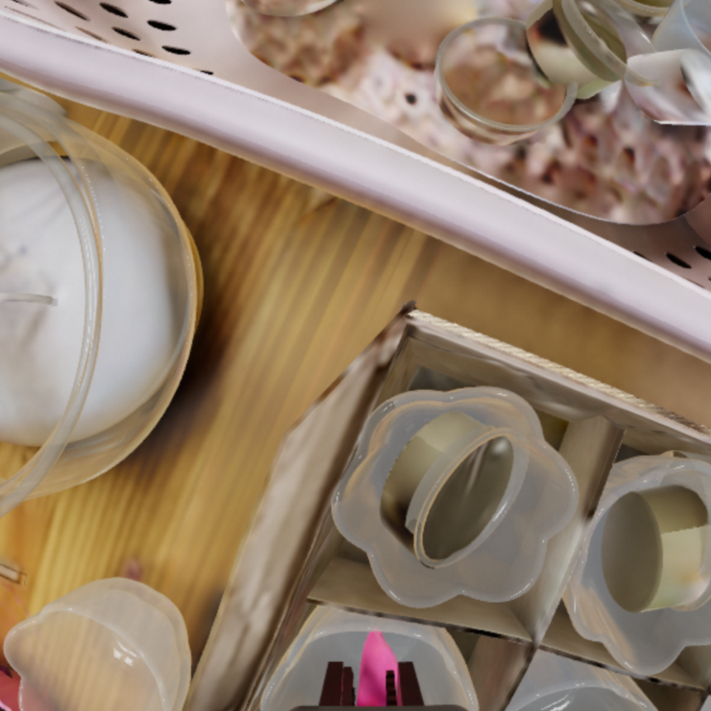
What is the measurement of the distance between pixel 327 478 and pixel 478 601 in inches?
2.66

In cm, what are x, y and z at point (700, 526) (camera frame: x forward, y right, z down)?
(13.5, 8.8, 4.1)

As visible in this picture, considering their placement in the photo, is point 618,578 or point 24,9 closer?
point 24,9

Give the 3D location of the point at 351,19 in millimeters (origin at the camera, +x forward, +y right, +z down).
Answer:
(195, -2, -118)

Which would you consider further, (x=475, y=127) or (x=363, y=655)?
(x=475, y=127)

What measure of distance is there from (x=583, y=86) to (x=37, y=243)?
0.170 m

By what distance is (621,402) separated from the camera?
0.123 metres

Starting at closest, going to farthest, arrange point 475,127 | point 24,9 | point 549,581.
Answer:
point 24,9, point 549,581, point 475,127

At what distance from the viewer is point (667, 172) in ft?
0.627

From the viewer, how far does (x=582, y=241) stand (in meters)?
0.082

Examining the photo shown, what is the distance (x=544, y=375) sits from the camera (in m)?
0.127

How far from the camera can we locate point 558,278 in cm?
8.5

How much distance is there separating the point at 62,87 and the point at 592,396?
12.0cm

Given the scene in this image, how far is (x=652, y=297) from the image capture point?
0.082m

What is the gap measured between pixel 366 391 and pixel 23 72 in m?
0.090

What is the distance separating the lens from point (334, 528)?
0.153m

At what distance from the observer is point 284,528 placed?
124 mm
